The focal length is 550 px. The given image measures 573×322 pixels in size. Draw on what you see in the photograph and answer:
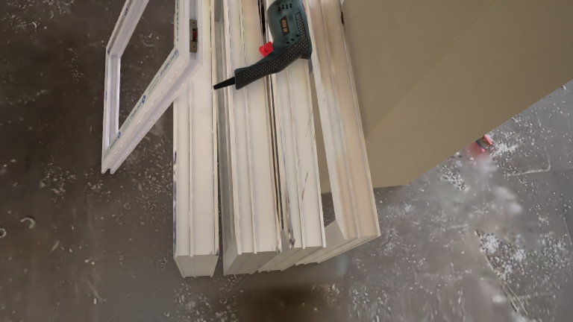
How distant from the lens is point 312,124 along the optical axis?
45.89 inches

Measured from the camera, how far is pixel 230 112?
3.803 feet

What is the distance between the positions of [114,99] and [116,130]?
0.357 feet

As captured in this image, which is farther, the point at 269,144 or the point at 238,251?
the point at 269,144

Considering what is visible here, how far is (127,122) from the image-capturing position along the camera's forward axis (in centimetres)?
135.4

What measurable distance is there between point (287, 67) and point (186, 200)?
1.188ft

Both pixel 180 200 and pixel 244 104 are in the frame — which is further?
pixel 244 104

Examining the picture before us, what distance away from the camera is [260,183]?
3.658ft

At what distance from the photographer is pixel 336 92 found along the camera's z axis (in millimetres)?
1197

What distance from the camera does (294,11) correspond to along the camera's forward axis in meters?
1.159

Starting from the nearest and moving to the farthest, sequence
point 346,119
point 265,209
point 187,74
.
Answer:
point 187,74 → point 265,209 → point 346,119

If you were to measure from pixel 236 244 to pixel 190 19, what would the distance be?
447 mm

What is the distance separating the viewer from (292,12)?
45.57 inches

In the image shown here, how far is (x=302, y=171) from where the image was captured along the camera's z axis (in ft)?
3.729

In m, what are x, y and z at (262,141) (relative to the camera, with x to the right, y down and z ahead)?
(-0.049, -0.041, 1.141)

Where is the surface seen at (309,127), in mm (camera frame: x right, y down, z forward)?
(49, -71, 1166)

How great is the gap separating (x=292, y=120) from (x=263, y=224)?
0.232 m
